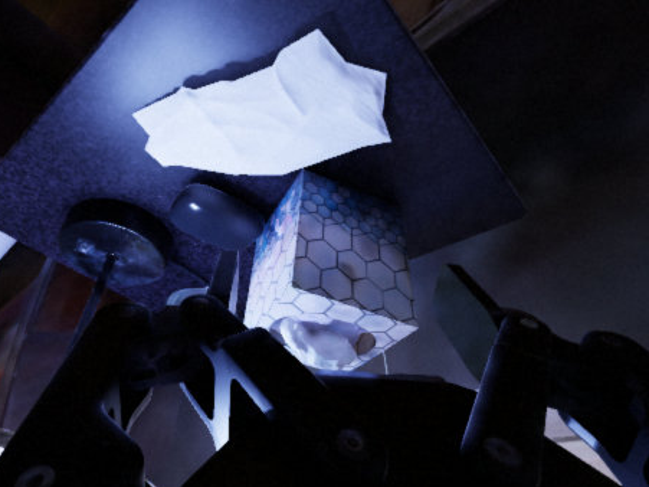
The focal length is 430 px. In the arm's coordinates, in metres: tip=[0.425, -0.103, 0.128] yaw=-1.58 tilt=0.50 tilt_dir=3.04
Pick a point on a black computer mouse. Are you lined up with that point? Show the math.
Black computer mouse: pixel (228, 224)
Where the gripper would land: (331, 50)
Error right in the image ≈ -0.070 m
Error up in the image ≈ -0.170 m
Image right, in the arm's axes = (cos(yaw), sin(yaw)) = (cos(-1.58), sin(-1.58)) = (-0.009, -1.000)
Image up, in the arm's axes = (-sin(yaw), cos(yaw)) = (1.000, -0.009)
Move = error right × image right + error up × image up = -0.070 × (-0.009, -1.000) + (-0.170) × (1.000, -0.009) = (-0.169, 0.072) m
Target = tip + move = (0.425, -0.103) + (-0.169, 0.072) = (0.256, -0.031) m
Length of the move = √((-0.169)² + 0.072²) = 0.184 m
Lined up (within 0.02 m)? 0.184 ≥ 0.02, so no
